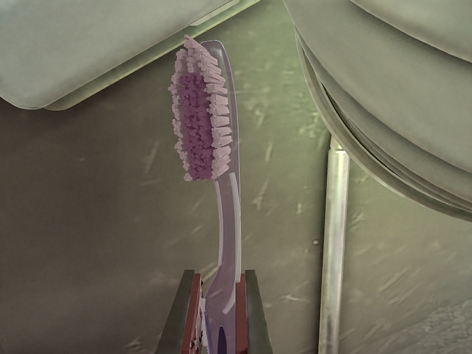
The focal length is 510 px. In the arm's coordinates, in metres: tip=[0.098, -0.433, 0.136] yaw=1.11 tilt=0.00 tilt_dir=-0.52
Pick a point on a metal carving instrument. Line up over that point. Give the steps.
Metal carving instrument: pixel (339, 191)
Spot straight below the gripper: (222, 256)
Error right in the image: about 0.043 m
Error up in the image: about 0.029 m
Image right, in the arm's axes = (cos(yaw), sin(yaw)) = (cos(1.11), sin(1.11)) = (0.445, 0.896)
Image up, in the arm's axes = (-sin(yaw), cos(yaw)) = (-0.896, 0.445)
Move = error right * image right + error up * image up = 0.043 * (0.445, 0.896) + 0.029 * (-0.896, 0.445) = (-0.007, 0.051) m
Target = tip + move = (0.098, -0.433) + (-0.007, 0.051) = (0.091, -0.382) m
Distance to move = sqrt((-0.007)^2 + 0.051^2) = 0.051 m
Lined up before the move (within 0.02 m)? 0.051 >= 0.02, so no
